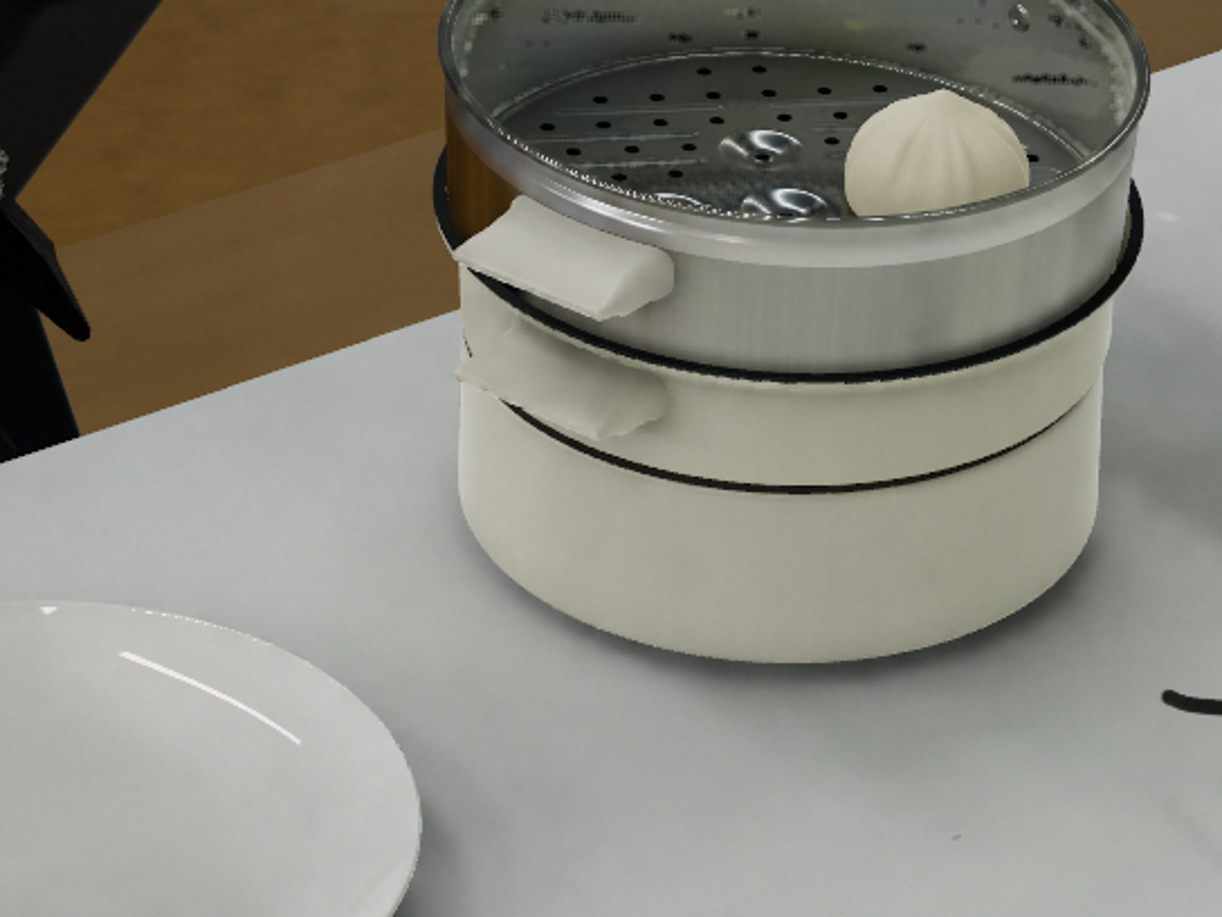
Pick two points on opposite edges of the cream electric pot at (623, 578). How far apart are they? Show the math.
Physical size ≈ 26.8 cm
Edge pixels: (469, 526), (1095, 511)
Size in the image = √((1095 − 469)² + (526 − 511)²) = 626 px
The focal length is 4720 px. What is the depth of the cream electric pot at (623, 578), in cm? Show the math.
Distance = focal length × physical size / size in the image = 4720 × 26.8 / 626 = 202.1 cm
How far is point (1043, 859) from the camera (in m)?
1.879
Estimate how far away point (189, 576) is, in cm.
201.0
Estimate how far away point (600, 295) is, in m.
1.834
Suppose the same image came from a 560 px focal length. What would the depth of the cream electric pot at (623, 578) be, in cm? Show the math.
Distance = focal length × physical size / size in the image = 560 × 26.8 / 626 = 24.0 cm
